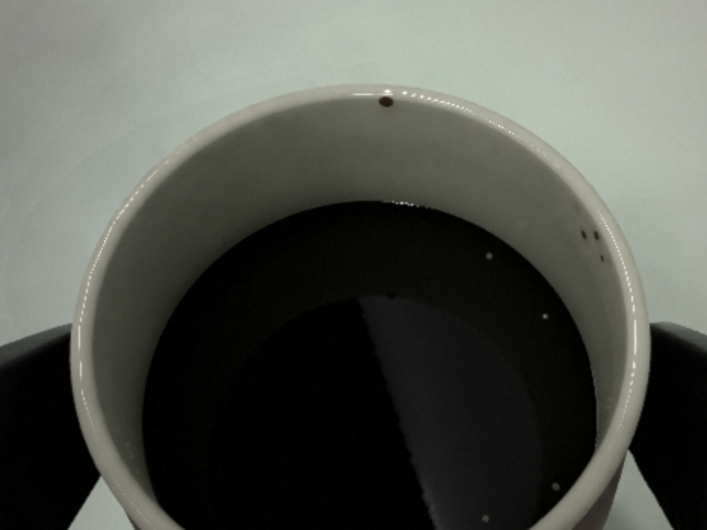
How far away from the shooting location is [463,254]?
145 mm

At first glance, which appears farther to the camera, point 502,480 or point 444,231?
point 444,231

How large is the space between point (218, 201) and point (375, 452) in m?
0.050

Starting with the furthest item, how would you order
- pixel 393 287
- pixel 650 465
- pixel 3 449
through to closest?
pixel 393 287, pixel 650 465, pixel 3 449

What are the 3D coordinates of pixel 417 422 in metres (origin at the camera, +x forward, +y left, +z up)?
(0.130, -0.011, -0.027)

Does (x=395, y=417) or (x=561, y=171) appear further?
(x=395, y=417)

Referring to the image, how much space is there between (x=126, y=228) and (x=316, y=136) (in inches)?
1.38

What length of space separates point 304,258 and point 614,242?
62mm

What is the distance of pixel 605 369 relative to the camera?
0.388 feet

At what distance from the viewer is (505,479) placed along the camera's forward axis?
0.407ft

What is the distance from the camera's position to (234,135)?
0.388ft

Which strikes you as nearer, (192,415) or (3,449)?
(3,449)

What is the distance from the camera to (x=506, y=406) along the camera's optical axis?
130 millimetres

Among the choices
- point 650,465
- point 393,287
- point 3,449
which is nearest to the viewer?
point 3,449

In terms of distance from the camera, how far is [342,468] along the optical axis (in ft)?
0.415

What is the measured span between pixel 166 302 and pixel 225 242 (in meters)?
0.016

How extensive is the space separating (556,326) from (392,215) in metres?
0.038

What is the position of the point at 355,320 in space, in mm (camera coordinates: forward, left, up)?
(139, 0, -10)

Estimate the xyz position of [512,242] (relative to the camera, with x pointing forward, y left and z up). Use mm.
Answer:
(143, -30, 4)

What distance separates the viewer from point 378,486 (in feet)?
0.410

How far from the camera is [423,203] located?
0.488 feet

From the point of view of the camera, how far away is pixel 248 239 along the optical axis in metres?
0.149
